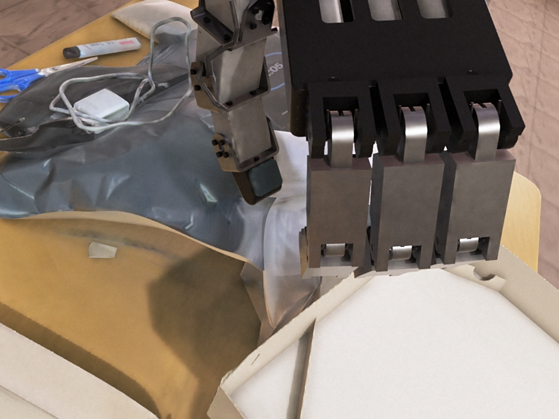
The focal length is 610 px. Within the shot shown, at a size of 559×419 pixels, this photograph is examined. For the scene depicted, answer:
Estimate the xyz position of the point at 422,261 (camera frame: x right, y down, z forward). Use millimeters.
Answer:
(68, 25, 294)

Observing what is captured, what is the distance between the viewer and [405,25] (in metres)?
0.294

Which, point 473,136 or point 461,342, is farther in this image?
point 461,342

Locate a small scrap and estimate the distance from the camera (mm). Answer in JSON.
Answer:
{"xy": [103, 253], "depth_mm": 638}

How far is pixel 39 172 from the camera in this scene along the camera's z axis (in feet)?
2.065

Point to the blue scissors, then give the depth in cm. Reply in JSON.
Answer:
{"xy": [23, 79], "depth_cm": 77.2}

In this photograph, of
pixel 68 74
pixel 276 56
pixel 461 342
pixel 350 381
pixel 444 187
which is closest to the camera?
pixel 444 187

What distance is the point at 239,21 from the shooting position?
322mm

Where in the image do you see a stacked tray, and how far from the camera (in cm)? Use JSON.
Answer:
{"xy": [299, 410], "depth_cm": 43.5}

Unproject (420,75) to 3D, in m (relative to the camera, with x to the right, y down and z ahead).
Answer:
(0.064, -0.061, 0.277)

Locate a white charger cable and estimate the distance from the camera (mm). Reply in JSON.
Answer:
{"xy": [118, 123], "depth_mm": 630}

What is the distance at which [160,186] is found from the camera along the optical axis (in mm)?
570

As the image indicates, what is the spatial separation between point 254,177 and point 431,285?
0.933 ft

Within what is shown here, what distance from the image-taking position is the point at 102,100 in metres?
0.694

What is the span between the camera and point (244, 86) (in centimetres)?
36.8

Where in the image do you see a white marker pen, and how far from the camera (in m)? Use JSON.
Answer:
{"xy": [85, 49], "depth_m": 0.853}

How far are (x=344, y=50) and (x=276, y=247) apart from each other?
0.931ft

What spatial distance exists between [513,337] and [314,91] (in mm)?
418

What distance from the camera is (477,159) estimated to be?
26.8 cm

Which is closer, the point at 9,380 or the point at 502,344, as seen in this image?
the point at 9,380

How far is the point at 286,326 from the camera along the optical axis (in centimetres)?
44.4

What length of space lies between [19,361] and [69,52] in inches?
19.12
